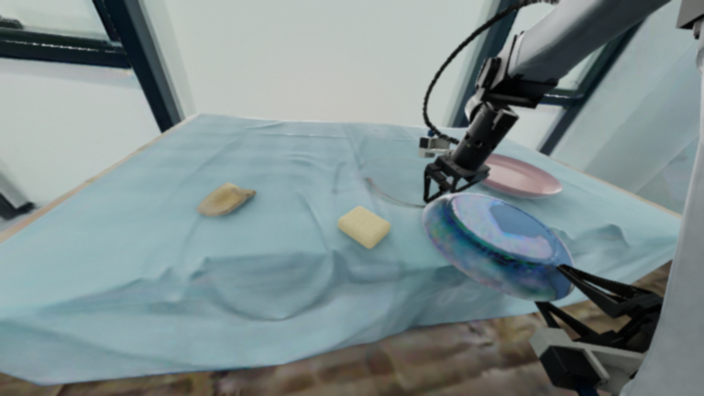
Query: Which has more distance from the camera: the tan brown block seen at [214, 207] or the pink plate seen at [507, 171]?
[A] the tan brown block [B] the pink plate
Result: [B] the pink plate
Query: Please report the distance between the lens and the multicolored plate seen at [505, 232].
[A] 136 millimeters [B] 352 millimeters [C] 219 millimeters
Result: [B] 352 millimeters
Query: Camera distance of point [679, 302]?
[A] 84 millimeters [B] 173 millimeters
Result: [A] 84 millimeters
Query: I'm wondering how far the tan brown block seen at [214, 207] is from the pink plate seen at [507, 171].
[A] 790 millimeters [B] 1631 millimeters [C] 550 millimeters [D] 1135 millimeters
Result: [A] 790 millimeters
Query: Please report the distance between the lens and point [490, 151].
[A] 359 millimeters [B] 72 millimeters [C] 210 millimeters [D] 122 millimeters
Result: [A] 359 millimeters
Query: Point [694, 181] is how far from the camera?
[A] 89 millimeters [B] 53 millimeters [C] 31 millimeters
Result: [A] 89 millimeters
